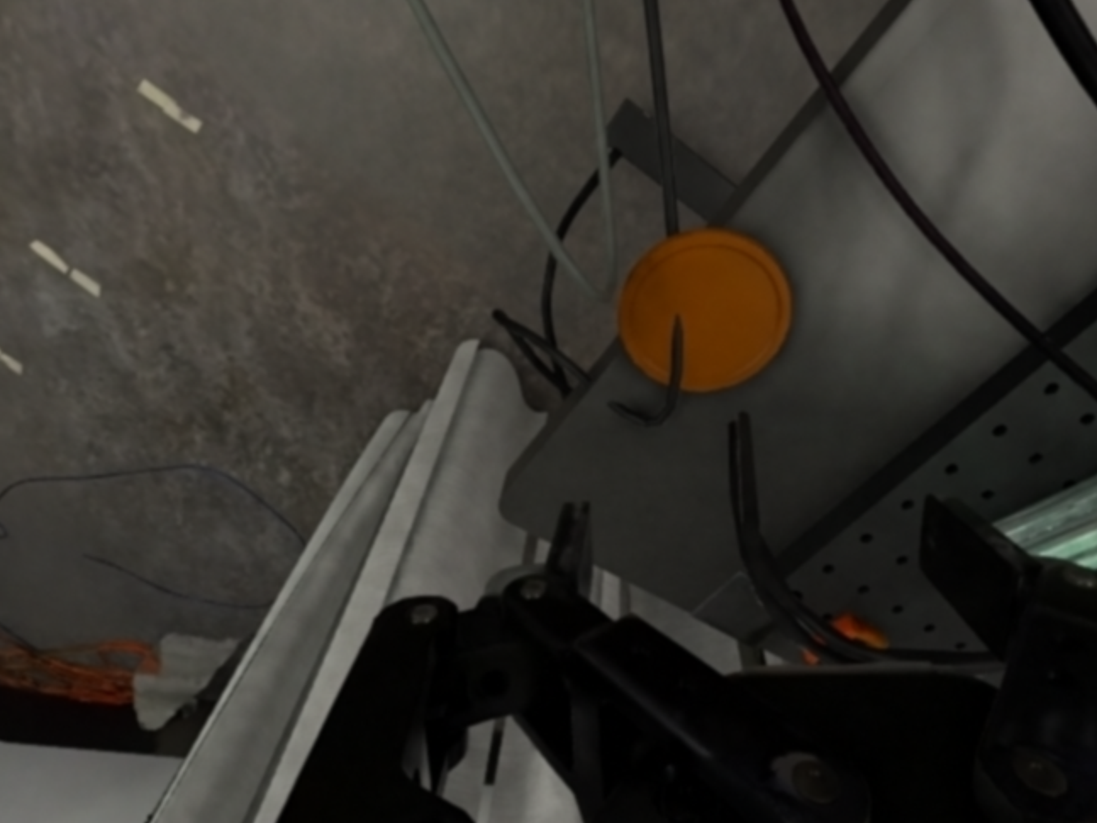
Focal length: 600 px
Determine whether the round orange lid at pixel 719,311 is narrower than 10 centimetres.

yes

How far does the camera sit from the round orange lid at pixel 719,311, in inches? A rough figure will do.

9 inches

